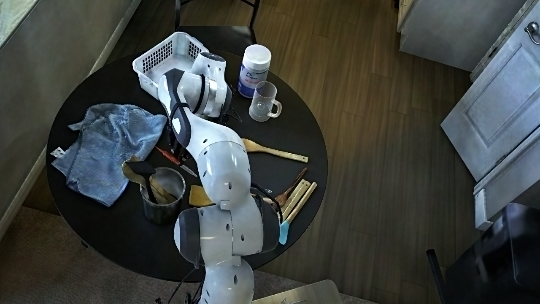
(1) From this vantage point, how far off is the brown spoon at (282,202)?
Solution: Its depth is about 179 centimetres.
(2) Which one is less deep in the scene, the white plastic basket at (149,77) or the blue grey cloth at (80,162)?
Solution: That's the blue grey cloth.
(3) Any idea how far the blue grey cloth at (80,162) is from the brown spoon at (282,202)?
Solution: About 73 centimetres, straight-line.
(4) Check if the black spatula at (144,167) is closer to camera than the wooden utensil at (252,147). Write 1 for yes and 0 for no.
Solution: 1
(5) how far away is the surface at (531,105) from the camera in this shot
Solution: Roughly 251 centimetres from the viewpoint.
(6) I'd like to know the distance between the wooden utensil at (252,147) and the white plastic basket at (149,77).
Solution: Approximately 53 centimetres.
(7) Find the distance between the surface at (130,110) and the camera.
Solution: Around 186 centimetres.
